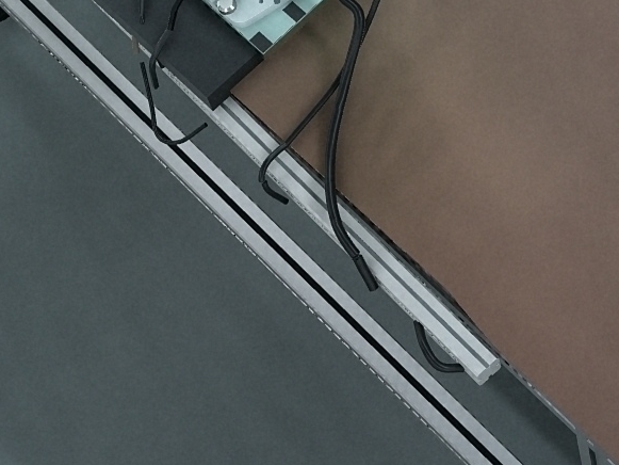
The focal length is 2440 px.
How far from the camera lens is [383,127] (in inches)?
82.69

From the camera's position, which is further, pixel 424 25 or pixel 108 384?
pixel 108 384

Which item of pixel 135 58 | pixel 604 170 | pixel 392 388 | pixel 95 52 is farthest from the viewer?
pixel 135 58

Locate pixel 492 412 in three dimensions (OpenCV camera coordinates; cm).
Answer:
(20.9, 20.5, 278.6)

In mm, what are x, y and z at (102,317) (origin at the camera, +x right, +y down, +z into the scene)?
(-247, 101, 2914)

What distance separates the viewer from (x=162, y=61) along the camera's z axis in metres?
2.16

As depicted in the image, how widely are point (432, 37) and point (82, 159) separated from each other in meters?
0.96

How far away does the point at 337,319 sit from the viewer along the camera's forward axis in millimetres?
2667

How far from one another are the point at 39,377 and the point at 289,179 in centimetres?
87.2

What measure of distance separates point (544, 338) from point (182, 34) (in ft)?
1.41

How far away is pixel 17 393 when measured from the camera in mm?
2892

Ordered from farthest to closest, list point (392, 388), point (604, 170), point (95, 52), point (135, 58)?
point (135, 58) > point (95, 52) > point (392, 388) > point (604, 170)

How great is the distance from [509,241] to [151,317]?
0.94 m

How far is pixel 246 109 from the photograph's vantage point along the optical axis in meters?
2.17

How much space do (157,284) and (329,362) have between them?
237 mm

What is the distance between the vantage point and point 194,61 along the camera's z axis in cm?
213.6

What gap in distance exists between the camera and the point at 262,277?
114.21 inches

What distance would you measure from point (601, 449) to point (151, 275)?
3.387 feet

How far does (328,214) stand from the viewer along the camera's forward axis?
206.4 cm

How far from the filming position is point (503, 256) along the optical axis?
6.671 feet

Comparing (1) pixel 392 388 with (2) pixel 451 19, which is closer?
(2) pixel 451 19

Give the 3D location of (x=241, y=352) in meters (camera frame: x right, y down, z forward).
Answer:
(-0.080, 0.141, 2.866)

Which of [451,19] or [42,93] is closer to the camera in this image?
[451,19]
